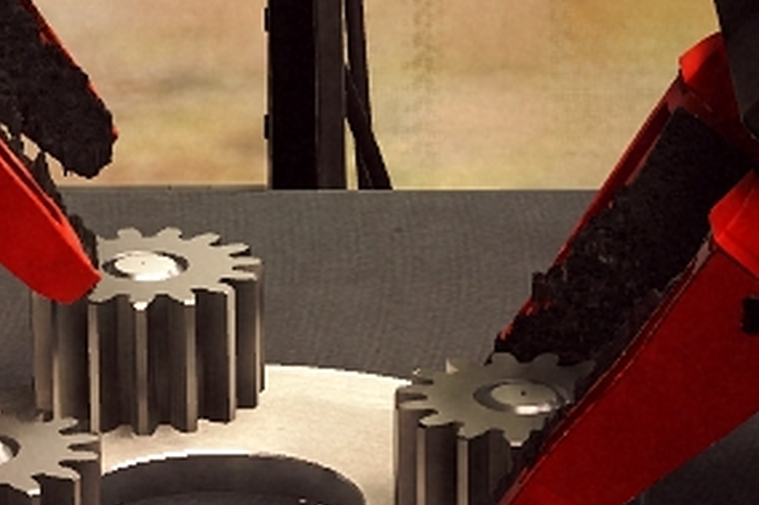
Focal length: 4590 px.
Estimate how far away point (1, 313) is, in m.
0.90
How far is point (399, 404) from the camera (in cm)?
75.9
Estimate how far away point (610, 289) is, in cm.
78.8
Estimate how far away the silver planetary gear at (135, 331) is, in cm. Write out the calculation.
Physical size ~ 4.2 cm
Edges: (32, 331), (264, 331)
Apparent size = 264 - 32 = 232 px
Distance from the camera = focal length * physical size / apparent size = 4590 * 4.2 / 232 = 83.1 cm
